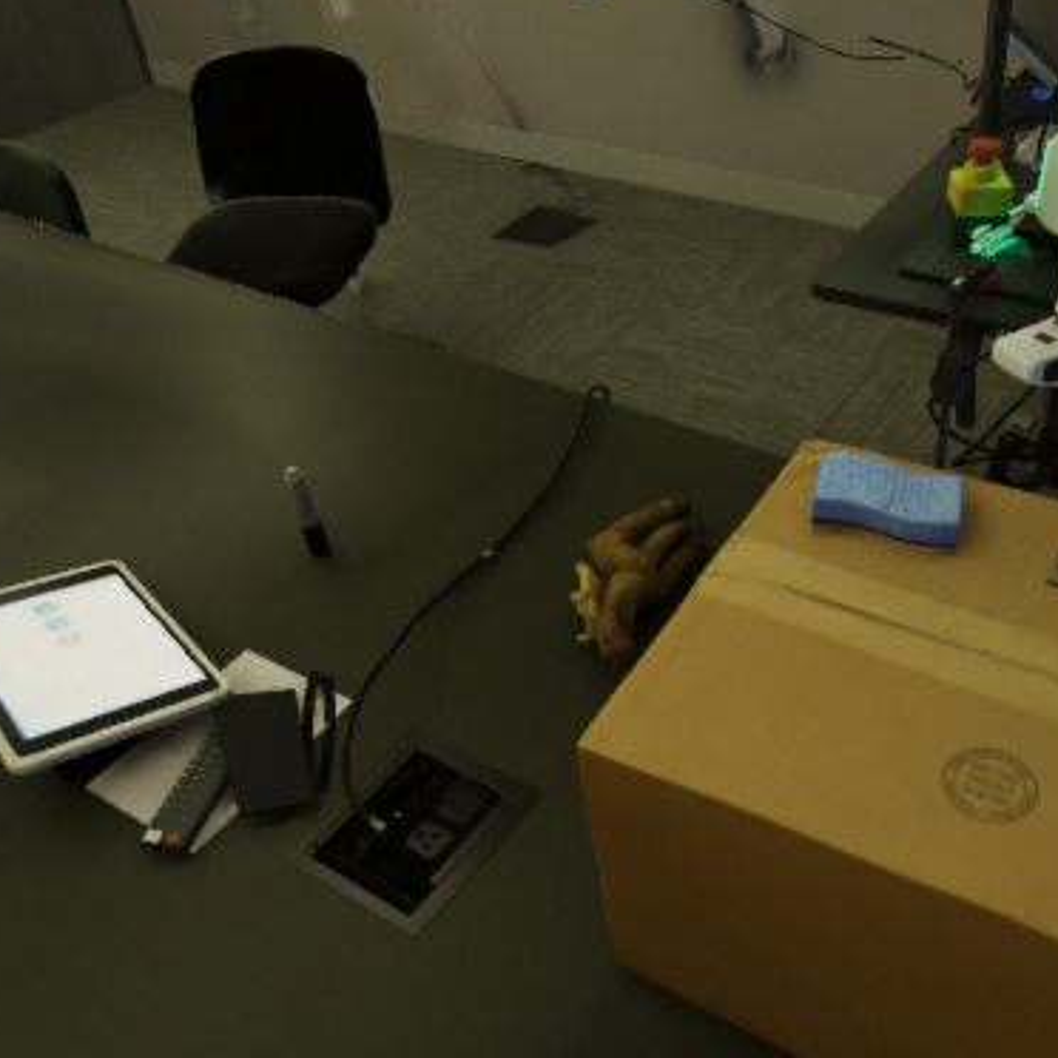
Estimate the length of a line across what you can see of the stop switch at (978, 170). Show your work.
True size ≈ 10.0 cm
Edge pixels: (978, 136), (978, 226)
Apparent size = 226 - 136 = 90 px
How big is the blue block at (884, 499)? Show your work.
True size ≈ 10.5 cm
Edge pixels: (816, 485), (960, 515)
Apparent size = √((960 - 816)² + (515 - 485)²) = 147 px
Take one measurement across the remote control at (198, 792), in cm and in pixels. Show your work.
True size ≈ 9.4 cm
Edge pixels: (159, 850), (222, 757)
Apparent size = √((222 - 159)² + (850 - 757)²) = 112 px
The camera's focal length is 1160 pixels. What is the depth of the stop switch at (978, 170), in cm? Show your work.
Depth = focal length · true size / apparent size = 1160 · 10.0 / 90 = 128.9 cm
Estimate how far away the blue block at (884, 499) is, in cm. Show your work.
Depth = focal length · true size / apparent size = 1160 · 10.5 / 147 = 82.9 cm
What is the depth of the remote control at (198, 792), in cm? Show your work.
Depth = focal length · true size / apparent size = 1160 · 9.4 / 112 = 97.4 cm
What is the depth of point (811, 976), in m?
0.74
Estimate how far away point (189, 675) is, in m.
1.08
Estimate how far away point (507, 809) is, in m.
0.99
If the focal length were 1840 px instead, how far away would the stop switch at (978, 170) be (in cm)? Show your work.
Depth = focal length · true size / apparent size = 1840 · 10.0 / 90 = 204.4 cm
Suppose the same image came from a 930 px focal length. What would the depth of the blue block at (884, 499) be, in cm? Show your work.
Depth = focal length · true size / apparent size = 930 · 10.5 / 147 = 66.4 cm
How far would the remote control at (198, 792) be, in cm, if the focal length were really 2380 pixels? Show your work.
Depth = focal length · true size / apparent size = 2380 · 9.4 / 112 = 199.8 cm
